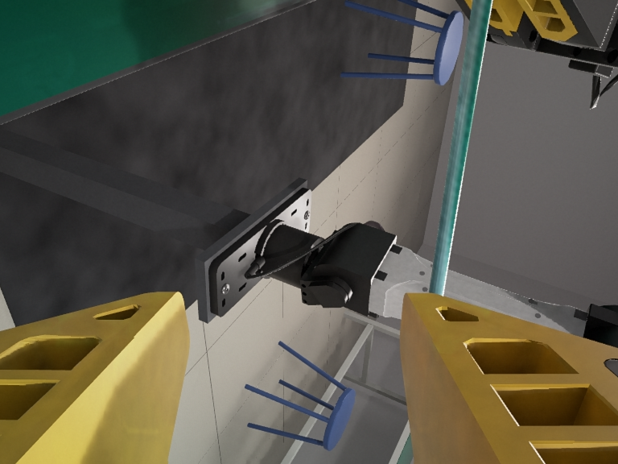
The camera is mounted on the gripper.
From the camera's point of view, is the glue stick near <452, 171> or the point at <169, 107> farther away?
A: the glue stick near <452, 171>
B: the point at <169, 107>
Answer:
B
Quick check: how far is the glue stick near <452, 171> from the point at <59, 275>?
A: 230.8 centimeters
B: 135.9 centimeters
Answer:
B
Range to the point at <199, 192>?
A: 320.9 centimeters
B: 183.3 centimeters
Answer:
B
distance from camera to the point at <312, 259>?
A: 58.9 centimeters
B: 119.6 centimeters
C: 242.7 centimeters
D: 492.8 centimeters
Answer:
A
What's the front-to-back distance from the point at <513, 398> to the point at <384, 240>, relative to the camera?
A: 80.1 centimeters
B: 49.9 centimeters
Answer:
B
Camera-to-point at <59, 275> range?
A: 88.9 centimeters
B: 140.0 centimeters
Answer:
B
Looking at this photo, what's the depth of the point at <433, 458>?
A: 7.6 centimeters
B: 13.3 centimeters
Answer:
A
